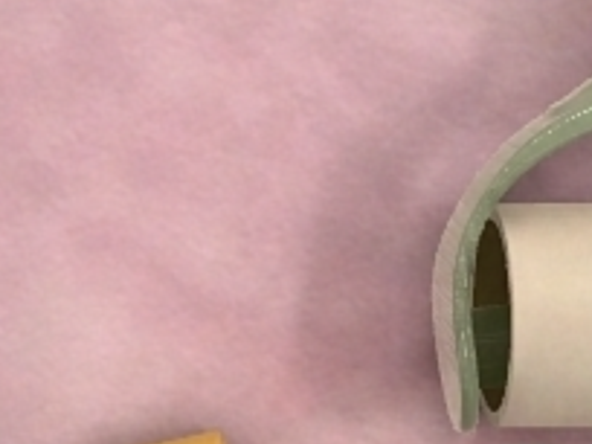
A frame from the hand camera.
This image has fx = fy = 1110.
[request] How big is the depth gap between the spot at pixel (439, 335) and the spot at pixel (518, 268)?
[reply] roughly 32 millimetres
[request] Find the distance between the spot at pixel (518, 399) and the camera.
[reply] roughly 207 millimetres
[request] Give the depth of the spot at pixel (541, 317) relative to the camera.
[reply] roughly 202 millimetres
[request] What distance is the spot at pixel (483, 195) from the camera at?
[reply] roughly 208 millimetres
